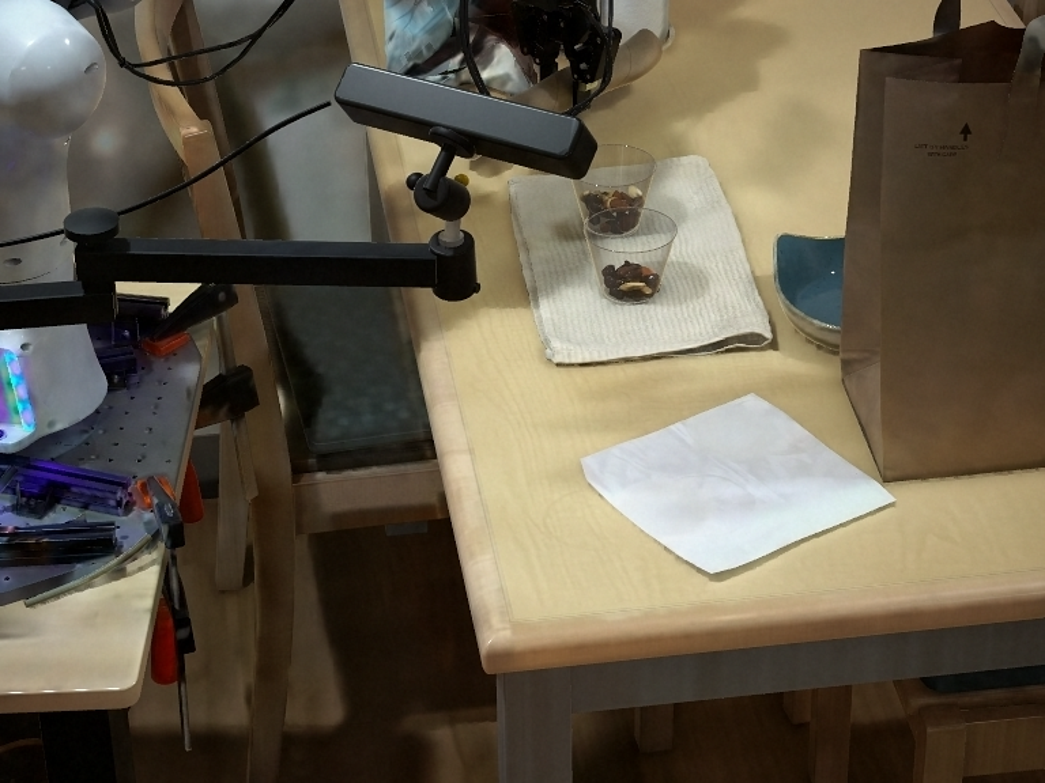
**Question:** Quick one: is the clear plastic cup at 626,250 under 0.05 m wide? Write 1 for yes and 0 for no.
**Answer:** 0

**Question:** What's the distance from my viewpoint to the white paper napkin at 720,509?
**Answer:** Around 2.35 m.

